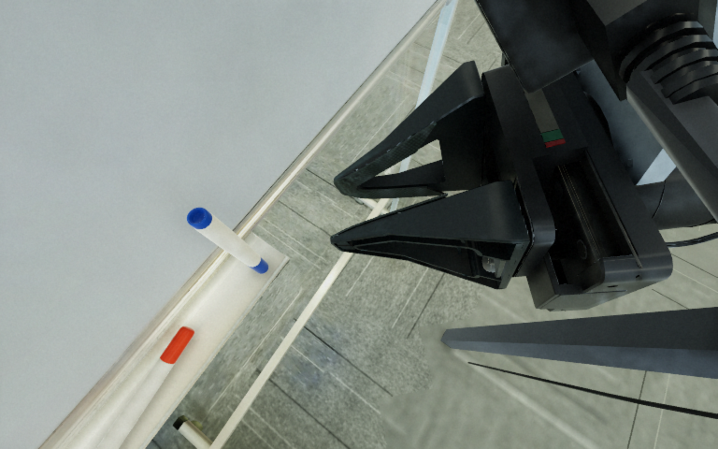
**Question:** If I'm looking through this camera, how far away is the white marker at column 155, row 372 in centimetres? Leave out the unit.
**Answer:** 18.0

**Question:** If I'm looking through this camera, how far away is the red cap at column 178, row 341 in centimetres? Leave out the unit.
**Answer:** 18.8

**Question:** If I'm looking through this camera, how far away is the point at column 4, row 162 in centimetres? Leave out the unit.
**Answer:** 8.7

